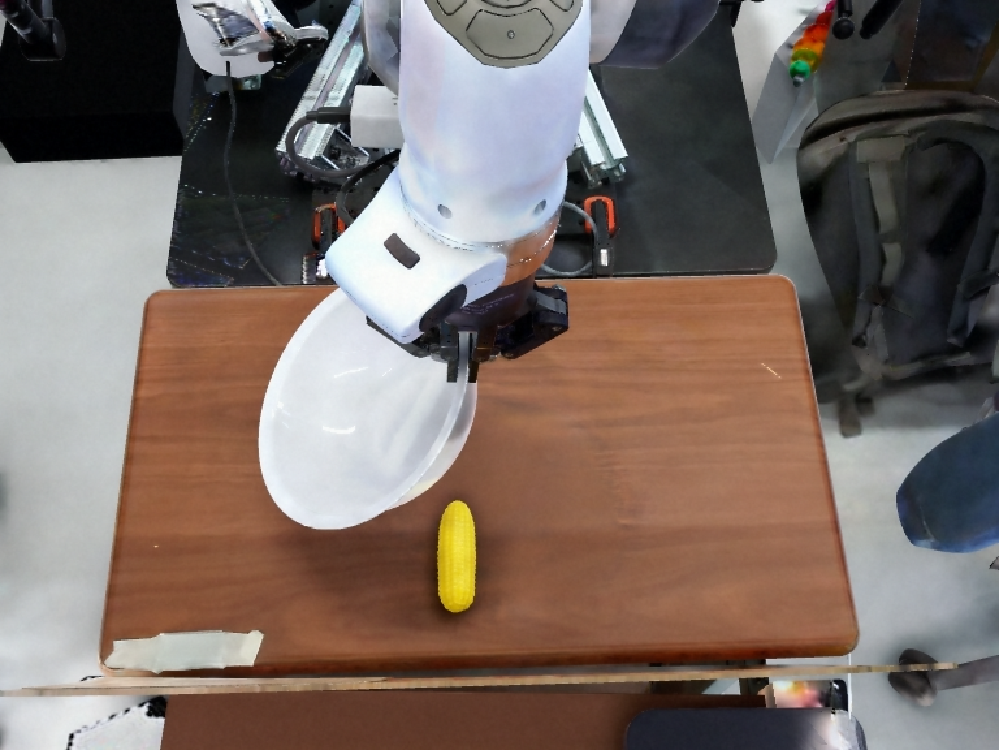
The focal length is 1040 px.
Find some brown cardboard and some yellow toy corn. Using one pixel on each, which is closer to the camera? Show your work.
Brown cardboard: pixel (107, 688), depth ≈ 65.4 cm
Yellow toy corn: pixel (453, 564), depth ≈ 81.2 cm
Compare the depths: 65.4 < 81.2
Closer: brown cardboard
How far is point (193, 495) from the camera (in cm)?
86.6
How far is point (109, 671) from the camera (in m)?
0.805
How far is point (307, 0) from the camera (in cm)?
106.5
